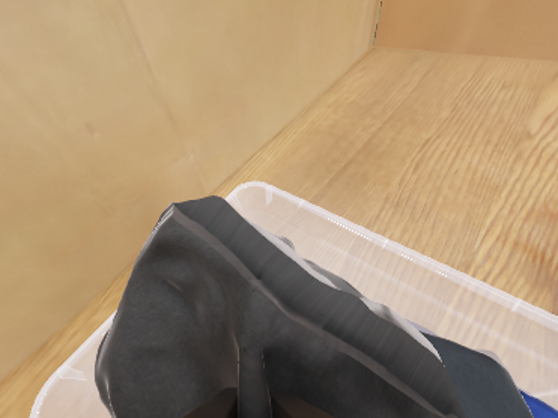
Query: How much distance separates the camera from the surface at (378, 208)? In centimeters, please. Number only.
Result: 40.2
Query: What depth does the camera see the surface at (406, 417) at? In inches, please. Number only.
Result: 3.2
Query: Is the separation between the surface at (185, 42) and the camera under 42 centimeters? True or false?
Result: true
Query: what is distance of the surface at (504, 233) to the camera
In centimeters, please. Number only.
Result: 36.9
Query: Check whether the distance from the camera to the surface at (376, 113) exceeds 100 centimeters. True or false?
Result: false
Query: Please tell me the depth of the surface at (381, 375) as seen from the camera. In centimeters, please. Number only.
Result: 8.7
